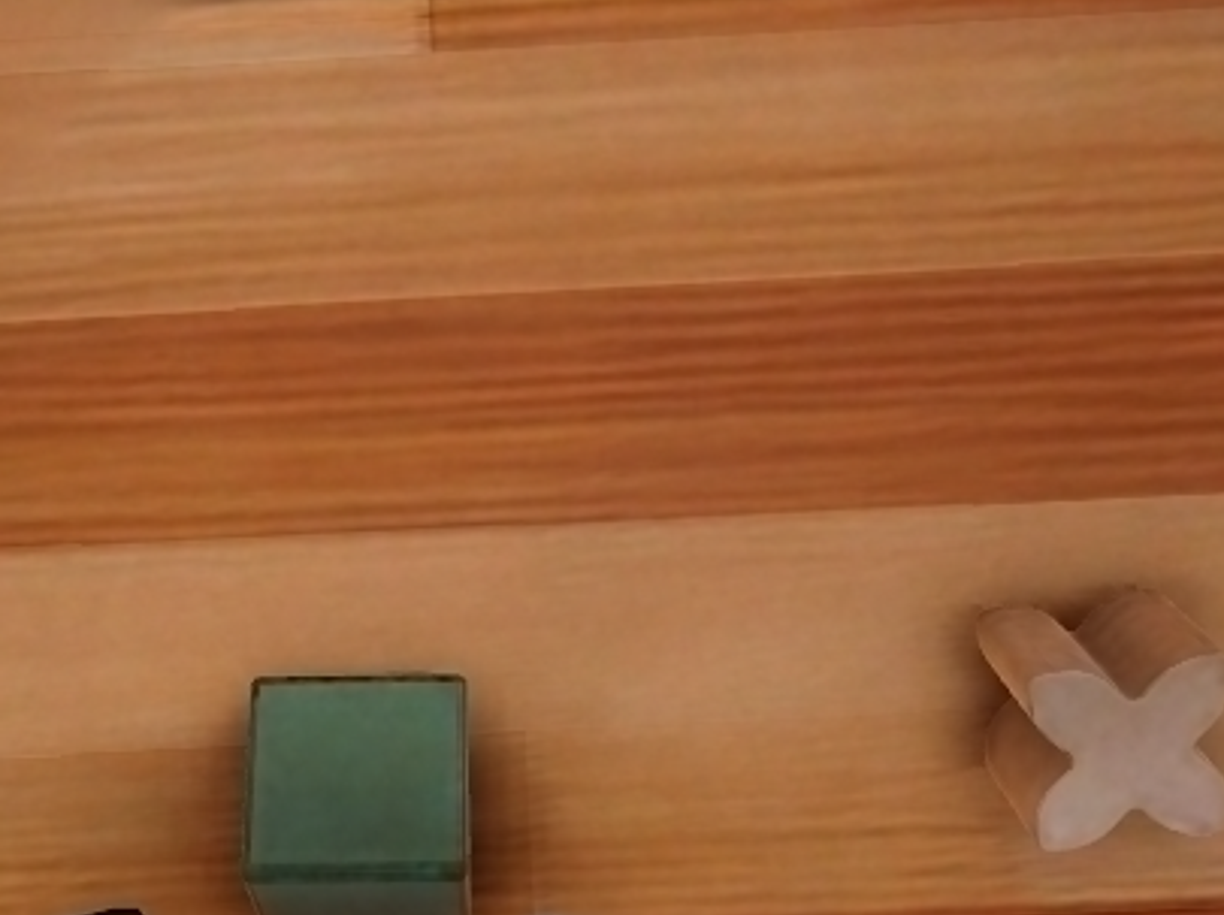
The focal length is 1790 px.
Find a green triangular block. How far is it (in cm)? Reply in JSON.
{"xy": [352, 819], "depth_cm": 23.5}
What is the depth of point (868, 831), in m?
0.251
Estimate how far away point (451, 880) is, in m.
0.233
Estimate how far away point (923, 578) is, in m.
0.239
